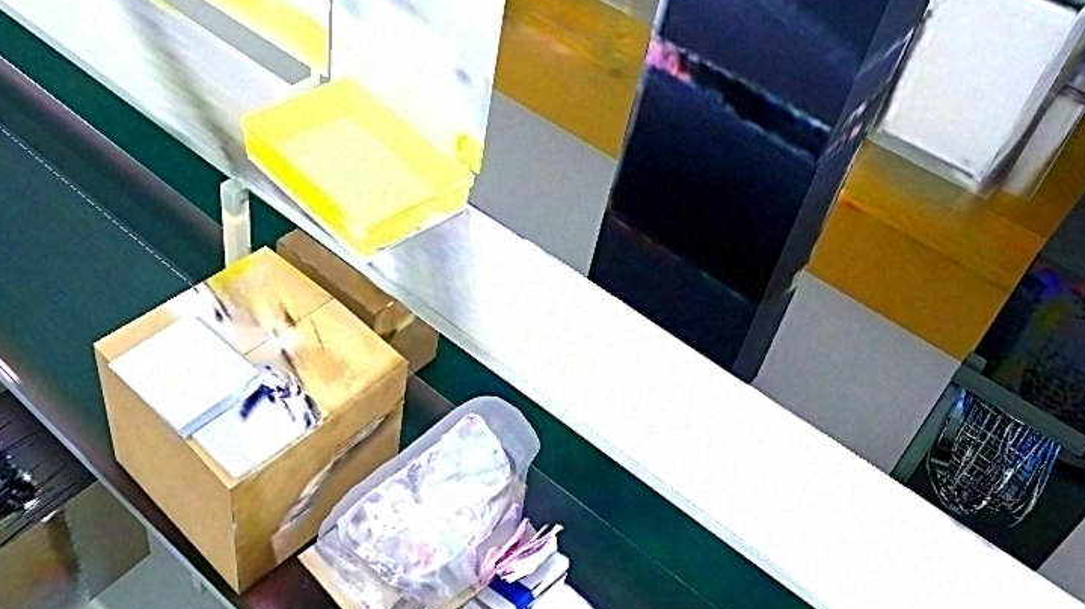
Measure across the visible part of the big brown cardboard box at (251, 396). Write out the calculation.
True span ≈ 53.9 cm
Endpoints: (146, 492), (348, 310)
Span in pixels = √((348 − 146)² + (492 − 310)²) = 272 px
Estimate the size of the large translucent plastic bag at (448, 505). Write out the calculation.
True span ≈ 42.6 cm
Endpoints: (352, 589), (534, 431)
Span in pixels = √((534 − 352)² + (589 − 431)²) = 241 px
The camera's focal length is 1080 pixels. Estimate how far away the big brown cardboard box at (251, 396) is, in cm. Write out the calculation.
Depth = focal length × true span ÷ span in pixels = 1080 × 53.9 ÷ 272 = 214.0 cm
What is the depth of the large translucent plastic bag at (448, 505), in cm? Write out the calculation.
Depth = focal length × true span ÷ span in pixels = 1080 × 42.6 ÷ 241 = 190.9 cm
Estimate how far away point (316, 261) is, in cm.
225.1
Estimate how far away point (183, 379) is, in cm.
191.2
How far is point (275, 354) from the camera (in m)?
1.987
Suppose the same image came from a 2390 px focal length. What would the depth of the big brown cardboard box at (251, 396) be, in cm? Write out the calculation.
Depth = focal length × true span ÷ span in pixels = 2390 × 53.9 ÷ 272 = 473.6 cm
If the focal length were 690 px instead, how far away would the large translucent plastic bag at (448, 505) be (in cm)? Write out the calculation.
Depth = focal length × true span ÷ span in pixels = 690 × 42.6 ÷ 241 = 122.0 cm
